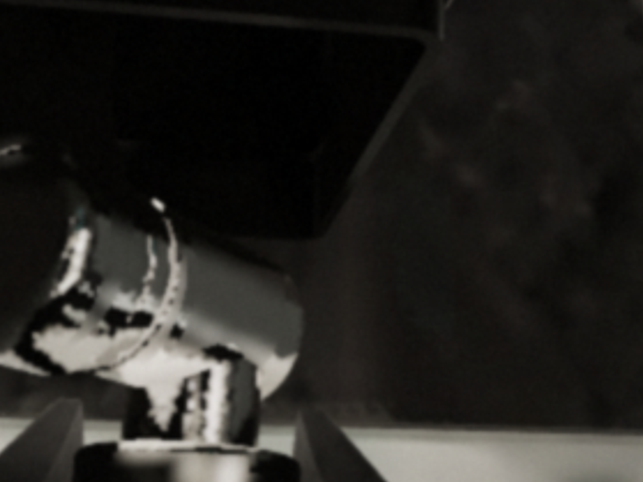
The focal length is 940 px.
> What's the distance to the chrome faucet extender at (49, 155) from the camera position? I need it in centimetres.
About 8.7 centimeters
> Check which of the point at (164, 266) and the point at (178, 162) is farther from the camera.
The point at (178, 162)
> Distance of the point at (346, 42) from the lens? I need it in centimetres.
About 13.8 centimeters
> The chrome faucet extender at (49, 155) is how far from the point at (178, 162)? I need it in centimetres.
About 5.4 centimeters
